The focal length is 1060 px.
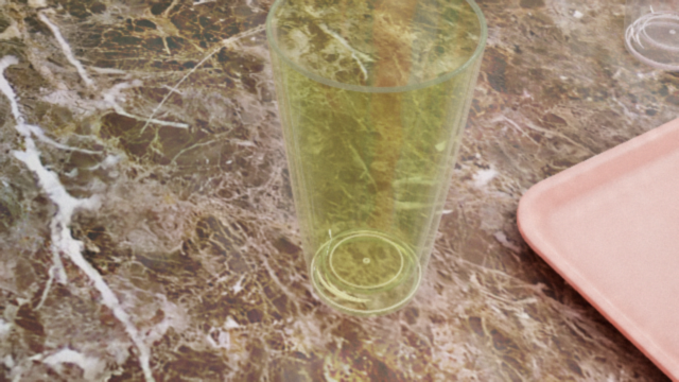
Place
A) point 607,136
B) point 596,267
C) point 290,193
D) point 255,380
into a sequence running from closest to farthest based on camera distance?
1. point 255,380
2. point 596,267
3. point 290,193
4. point 607,136

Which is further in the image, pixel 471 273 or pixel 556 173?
pixel 556 173

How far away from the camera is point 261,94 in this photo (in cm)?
58.5

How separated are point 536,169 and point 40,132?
26.1cm

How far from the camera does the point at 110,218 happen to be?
51.2 cm

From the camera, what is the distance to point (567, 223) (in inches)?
20.04

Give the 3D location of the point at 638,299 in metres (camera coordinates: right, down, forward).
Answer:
(0.134, 0.049, 0.474)

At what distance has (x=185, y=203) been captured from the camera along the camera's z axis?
0.52 metres

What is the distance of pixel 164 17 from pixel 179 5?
1.5 cm

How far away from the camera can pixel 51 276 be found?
48.4 cm

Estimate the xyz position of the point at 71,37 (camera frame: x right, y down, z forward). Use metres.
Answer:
(-0.158, -0.090, 0.623)

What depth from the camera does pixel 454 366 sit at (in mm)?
449

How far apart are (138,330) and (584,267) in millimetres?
204

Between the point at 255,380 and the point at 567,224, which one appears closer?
the point at 255,380

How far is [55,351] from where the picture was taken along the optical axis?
452 millimetres

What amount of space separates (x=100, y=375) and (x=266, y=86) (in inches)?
8.23

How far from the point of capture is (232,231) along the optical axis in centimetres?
50.6
